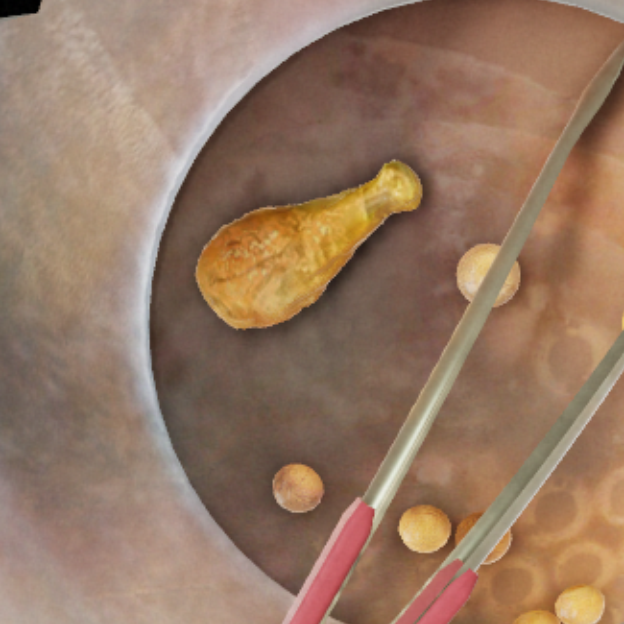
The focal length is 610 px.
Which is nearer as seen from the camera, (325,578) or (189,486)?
(325,578)

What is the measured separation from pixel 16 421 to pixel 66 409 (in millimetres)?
31

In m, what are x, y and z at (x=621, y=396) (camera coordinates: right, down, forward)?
(0.138, 0.038, 0.245)

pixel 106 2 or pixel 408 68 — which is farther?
pixel 408 68

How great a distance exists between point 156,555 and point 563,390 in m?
0.202

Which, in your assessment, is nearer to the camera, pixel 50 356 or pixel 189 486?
pixel 50 356

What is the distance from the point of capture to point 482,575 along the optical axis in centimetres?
27.6

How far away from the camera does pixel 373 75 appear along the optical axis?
0.816 feet

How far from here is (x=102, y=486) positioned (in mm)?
250

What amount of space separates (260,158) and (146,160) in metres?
0.052

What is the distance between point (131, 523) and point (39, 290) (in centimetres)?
11.3

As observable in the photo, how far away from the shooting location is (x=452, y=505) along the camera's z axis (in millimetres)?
273

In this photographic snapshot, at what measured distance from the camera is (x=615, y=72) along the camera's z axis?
0.203 metres

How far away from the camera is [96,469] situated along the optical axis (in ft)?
0.819

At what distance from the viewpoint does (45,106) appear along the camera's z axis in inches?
6.70

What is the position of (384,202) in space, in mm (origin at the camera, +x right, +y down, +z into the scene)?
(29, -45, 246)

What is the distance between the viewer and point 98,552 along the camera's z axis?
232 millimetres
